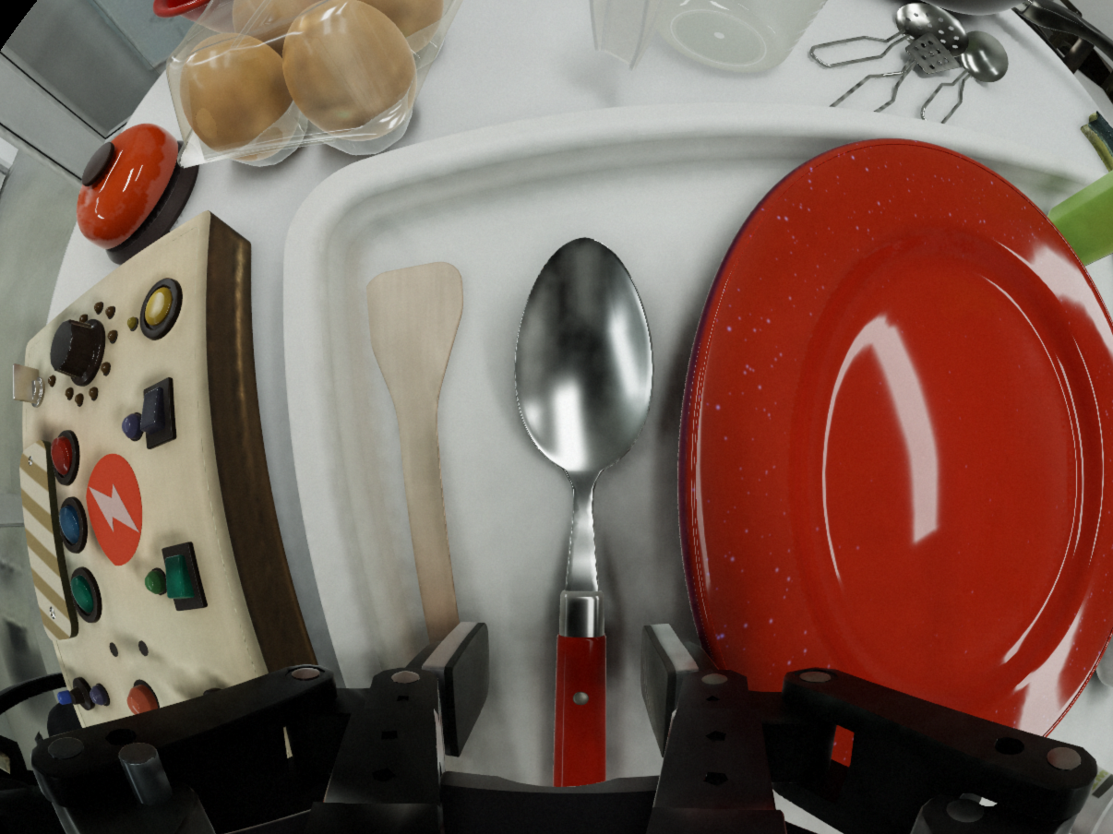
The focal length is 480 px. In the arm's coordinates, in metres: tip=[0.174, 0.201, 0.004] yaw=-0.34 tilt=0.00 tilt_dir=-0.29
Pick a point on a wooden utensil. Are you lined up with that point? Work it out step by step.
Wooden utensil: pixel (427, 324)
Spot straight below the gripper: (565, 650)
Gap right in the picture ≈ -0.042 m
Gap up in the picture ≈ 0.095 m
Picture right, in the arm's axes = (cos(yaw), sin(yaw)) = (cos(-0.34), sin(-0.34)) = (0.943, -0.333)
Picture up, in the arm's axes = (-sin(yaw), cos(yaw)) = (0.333, 0.943)
Move = gap right × picture right + gap up × picture up = -0.042 × (0.943, -0.333) + 0.095 × (0.333, 0.943) = (-0.008, 0.104) m
Target = tip + move = (0.174, 0.201) + (-0.008, 0.104) = (0.166, 0.305) m
Length of the move = √((-0.008)² + 0.104²) = 0.104 m
Lined up (within 0.02 m)? 0.104 ≥ 0.02, so no
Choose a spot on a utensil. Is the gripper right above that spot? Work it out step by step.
Utensil: pixel (593, 383)
Spot straight below the gripper: (565, 650)
Gap right in the picture ≈ 0.008 m
Gap up in the picture ≈ 0.075 m
Picture right, in the arm's axes = (cos(yaw), sin(yaw)) = (cos(-0.34), sin(-0.34)) = (0.943, -0.333)
Picture up, in the arm's axes = (-sin(yaw), cos(yaw)) = (0.333, 0.943)
Move = gap right × picture right + gap up × picture up = 0.008 × (0.943, -0.333) + 0.075 × (0.333, 0.943) = (0.033, 0.068) m
Target = tip + move = (0.174, 0.201) + (0.033, 0.068) = (0.207, 0.269) m
Length of the move = √(0.033² + 0.068²) = 0.076 m
Lined up (within 0.02 m)? 0.076 ≥ 0.02, so no
